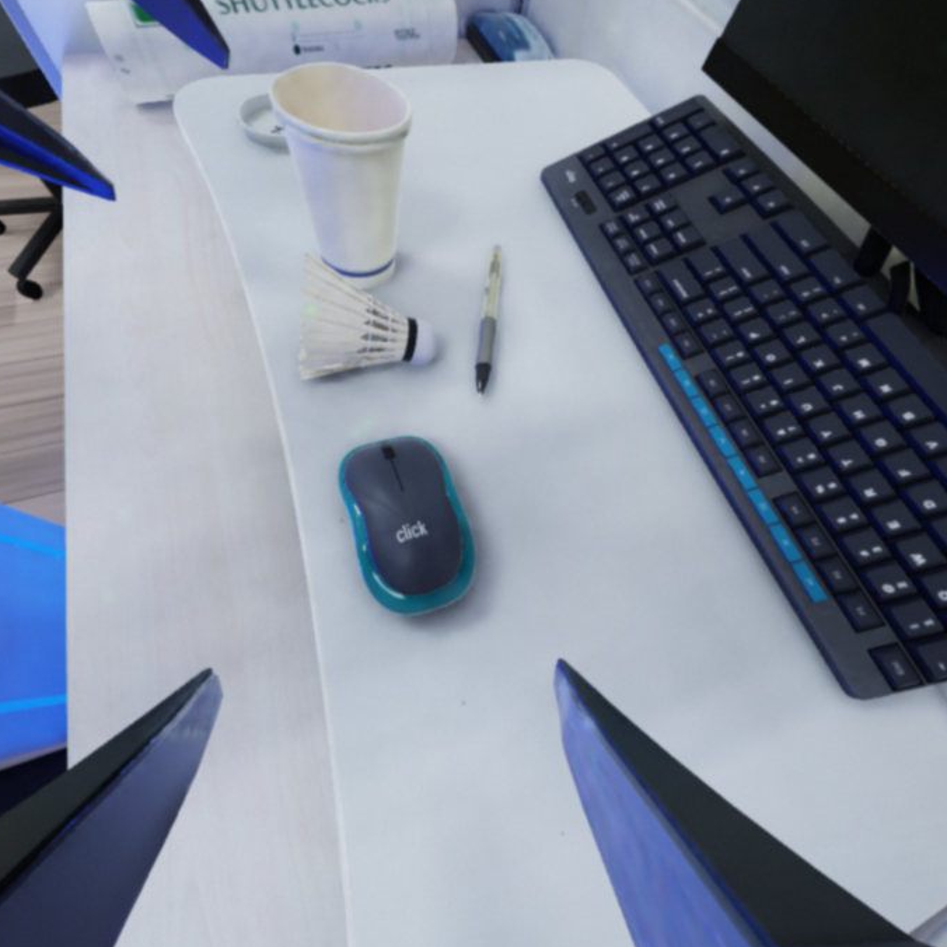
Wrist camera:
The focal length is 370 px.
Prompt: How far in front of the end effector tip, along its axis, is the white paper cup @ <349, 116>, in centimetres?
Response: approximately 22 centimetres

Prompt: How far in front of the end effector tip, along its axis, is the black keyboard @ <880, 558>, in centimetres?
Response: approximately 9 centimetres

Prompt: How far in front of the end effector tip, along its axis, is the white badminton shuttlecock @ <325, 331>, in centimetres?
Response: approximately 14 centimetres

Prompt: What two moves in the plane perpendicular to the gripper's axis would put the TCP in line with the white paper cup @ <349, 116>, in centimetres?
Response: left: 3 centimetres / up: 21 centimetres

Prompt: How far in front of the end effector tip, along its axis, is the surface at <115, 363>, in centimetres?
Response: approximately 25 centimetres

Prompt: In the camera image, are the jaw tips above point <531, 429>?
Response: no

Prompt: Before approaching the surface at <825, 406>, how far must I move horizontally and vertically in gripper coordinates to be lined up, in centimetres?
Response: right: 25 centimetres / up: 5 centimetres

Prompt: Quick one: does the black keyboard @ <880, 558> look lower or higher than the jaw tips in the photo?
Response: higher

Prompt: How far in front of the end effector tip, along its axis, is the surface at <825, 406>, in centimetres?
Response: approximately 14 centimetres

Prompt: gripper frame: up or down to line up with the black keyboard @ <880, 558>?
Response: down

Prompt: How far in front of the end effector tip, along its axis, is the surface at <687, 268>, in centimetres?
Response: approximately 23 centimetres

